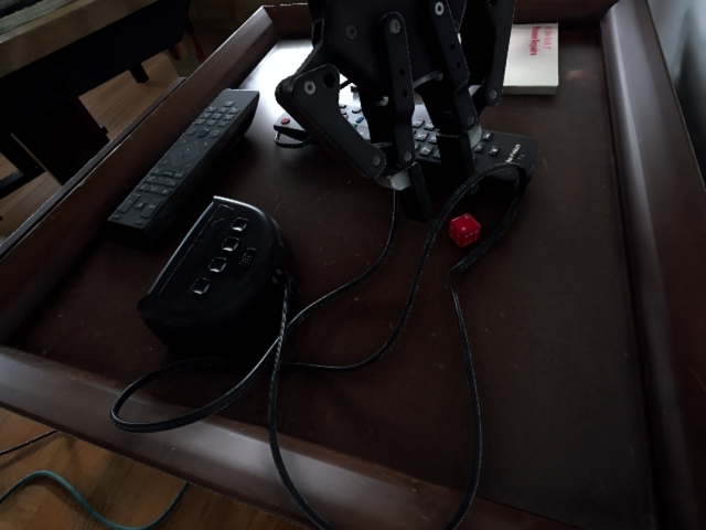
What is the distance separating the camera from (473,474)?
0.132m

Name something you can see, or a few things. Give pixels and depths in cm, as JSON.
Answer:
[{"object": "black electronic gadget", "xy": [230, 242], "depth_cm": 22.3}, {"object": "dark grey remote", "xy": [170, 177], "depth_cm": 30.6}, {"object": "black cable", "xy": [119, 401], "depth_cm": 17.1}]

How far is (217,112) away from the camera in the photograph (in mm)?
347

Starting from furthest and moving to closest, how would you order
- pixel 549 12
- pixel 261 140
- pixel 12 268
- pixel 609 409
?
pixel 549 12 → pixel 261 140 → pixel 12 268 → pixel 609 409

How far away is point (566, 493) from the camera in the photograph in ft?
0.519

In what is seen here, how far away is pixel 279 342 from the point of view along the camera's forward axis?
0.609 feet

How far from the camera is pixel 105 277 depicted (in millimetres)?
278

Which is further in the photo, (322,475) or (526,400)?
(526,400)

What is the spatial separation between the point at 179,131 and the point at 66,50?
13.31 inches

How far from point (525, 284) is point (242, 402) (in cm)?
17.3

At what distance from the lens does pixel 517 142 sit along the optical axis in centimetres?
25.6

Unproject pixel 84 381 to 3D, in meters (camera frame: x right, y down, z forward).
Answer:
(-0.148, 0.064, 0.208)

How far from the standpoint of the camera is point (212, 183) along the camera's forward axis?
12.85 inches

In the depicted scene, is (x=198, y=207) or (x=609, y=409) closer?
(x=609, y=409)

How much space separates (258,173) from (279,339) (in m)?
0.184

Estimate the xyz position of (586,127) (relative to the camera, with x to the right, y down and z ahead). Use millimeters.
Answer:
(182, -107, 294)

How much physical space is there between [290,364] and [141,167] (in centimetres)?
23.9

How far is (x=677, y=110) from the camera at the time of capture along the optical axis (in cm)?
24.7
